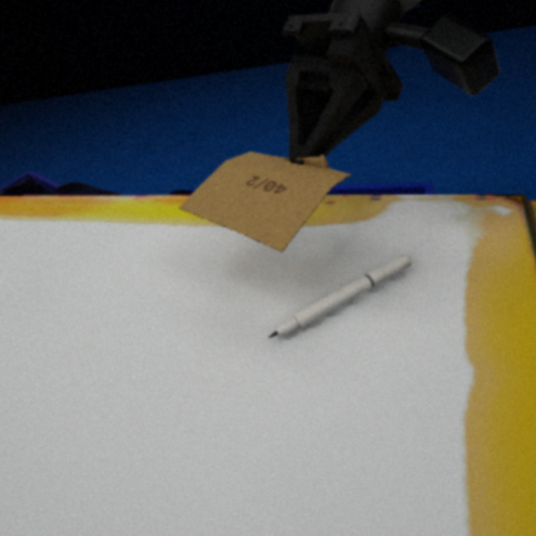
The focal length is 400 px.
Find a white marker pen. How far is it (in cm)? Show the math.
Pixel: (309, 312)
Opposite edges: (268, 337), (371, 279)
Apparent span = sqrt((371 - 268)^2 + (337 - 279)^2) = 118 px
Real span ≈ 9.0 cm
Depth = focal length * real span / apparent span = 400 * 9.0 / 118 = 30.5 cm
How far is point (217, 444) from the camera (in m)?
0.253
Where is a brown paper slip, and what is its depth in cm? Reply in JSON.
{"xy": [270, 204], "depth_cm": 29.7}
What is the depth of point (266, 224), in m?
0.285
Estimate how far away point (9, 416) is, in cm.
31.1
